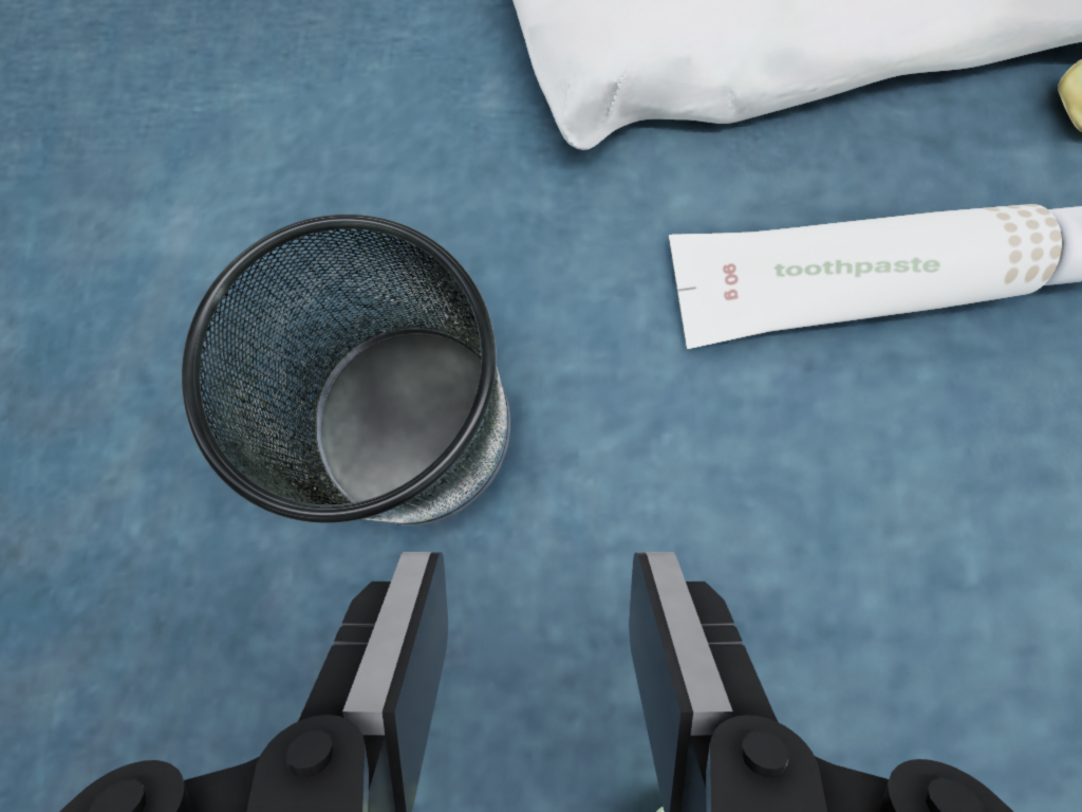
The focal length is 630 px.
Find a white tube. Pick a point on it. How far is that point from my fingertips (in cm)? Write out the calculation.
Where the fingertips would meet: at (538, 613), depth ~ 11.2 cm
White tube: at (1021, 257), depth ~ 25.2 cm
Ahead = object depth - fingertip depth = 25.2 - 11.2 = 14.0 cm
Right of the fingertips ~ 19.2 cm
Down from the fingertips ~ -9.6 cm
Total distance = sqrt(ahead**2 + right**2 + down**2) = sqrt(14.0**2 + 19.2**2 + (-9.6)**2) = 25.6 cm
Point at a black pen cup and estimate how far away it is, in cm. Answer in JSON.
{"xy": [405, 455], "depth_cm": 26.4}
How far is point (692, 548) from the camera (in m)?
0.259
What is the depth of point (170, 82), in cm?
31.1
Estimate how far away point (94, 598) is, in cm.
25.5
